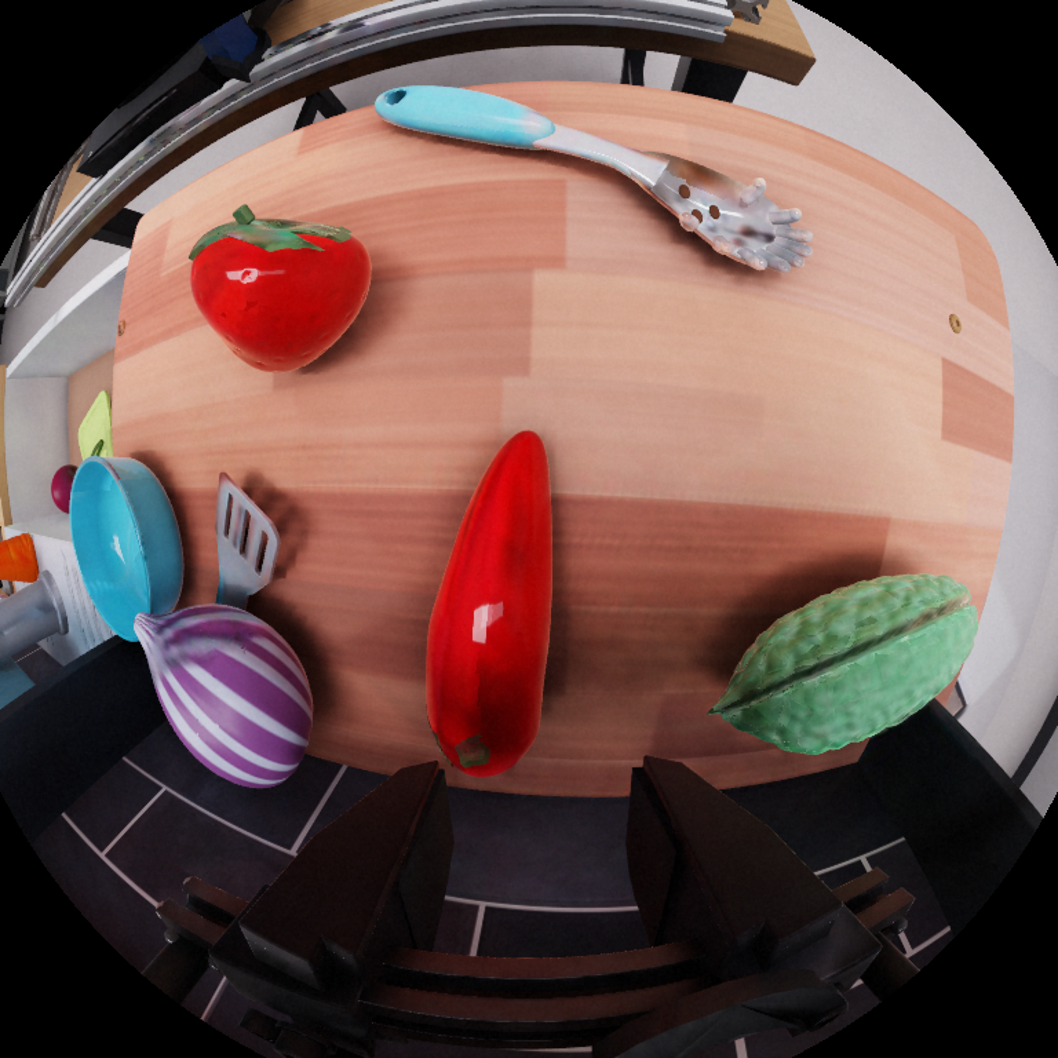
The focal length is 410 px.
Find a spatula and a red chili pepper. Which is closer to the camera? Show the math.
Spatula: pixel (247, 582), depth ≈ 11.0 cm
Red chili pepper: pixel (499, 623), depth ≈ 8.1 cm
Compare the depths: 8.1 < 11.0
Closer to the camera: red chili pepper
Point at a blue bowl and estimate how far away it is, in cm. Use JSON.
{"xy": [112, 517], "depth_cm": 11.4}
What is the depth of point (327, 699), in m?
0.124
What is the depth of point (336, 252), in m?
0.064
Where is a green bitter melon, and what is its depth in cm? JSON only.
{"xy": [903, 633], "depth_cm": 6.2}
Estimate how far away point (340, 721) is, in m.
0.126
